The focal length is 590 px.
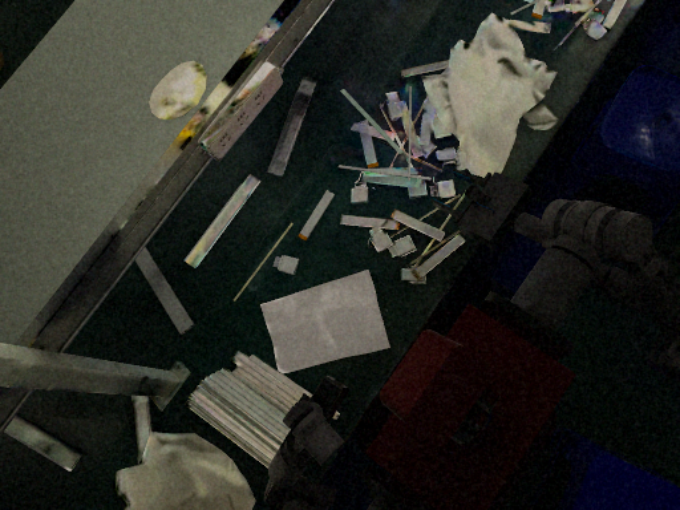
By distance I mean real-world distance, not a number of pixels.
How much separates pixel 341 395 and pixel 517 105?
0.811m

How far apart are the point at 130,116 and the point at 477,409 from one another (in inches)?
29.18

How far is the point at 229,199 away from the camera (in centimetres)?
152.0

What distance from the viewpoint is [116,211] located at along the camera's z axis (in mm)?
975

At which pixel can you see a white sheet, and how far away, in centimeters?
(324, 327), 139.9 centimeters

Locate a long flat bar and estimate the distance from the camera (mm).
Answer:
(209, 242), 1499 mm

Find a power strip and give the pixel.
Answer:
[268, 84]

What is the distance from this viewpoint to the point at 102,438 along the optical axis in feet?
4.690

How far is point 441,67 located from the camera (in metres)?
1.514

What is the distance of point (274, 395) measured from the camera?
134.1cm

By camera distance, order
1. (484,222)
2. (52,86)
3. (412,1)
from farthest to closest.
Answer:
(412,1) → (484,222) → (52,86)

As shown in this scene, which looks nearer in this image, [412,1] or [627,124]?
[412,1]

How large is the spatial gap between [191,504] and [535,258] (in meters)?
1.181

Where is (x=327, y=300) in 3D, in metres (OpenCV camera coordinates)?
(-0.030, 0.109, 1.414)

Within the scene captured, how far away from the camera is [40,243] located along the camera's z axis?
984 millimetres

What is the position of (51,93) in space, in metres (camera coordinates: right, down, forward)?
(-0.516, -0.288, 1.060)

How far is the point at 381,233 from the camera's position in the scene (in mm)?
1421

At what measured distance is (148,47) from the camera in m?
1.051

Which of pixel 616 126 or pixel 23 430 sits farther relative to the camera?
pixel 616 126

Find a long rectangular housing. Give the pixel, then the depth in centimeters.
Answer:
(279,375), 134.9 centimeters

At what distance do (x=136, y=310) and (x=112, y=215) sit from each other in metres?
0.581
